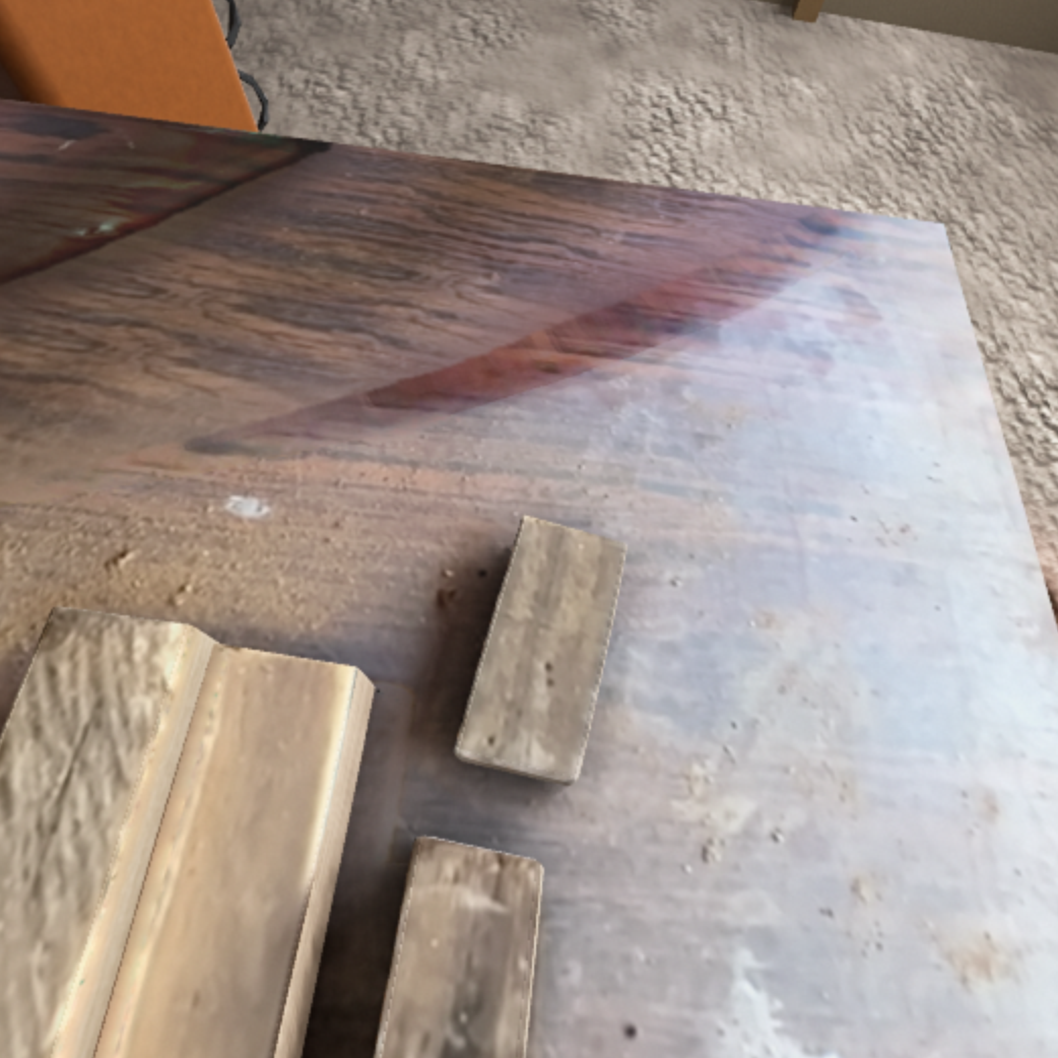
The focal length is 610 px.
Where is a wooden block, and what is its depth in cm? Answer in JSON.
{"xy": [563, 600], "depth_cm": 11.4}
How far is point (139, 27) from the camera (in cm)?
36.2
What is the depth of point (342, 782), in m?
0.099
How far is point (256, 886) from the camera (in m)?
0.090
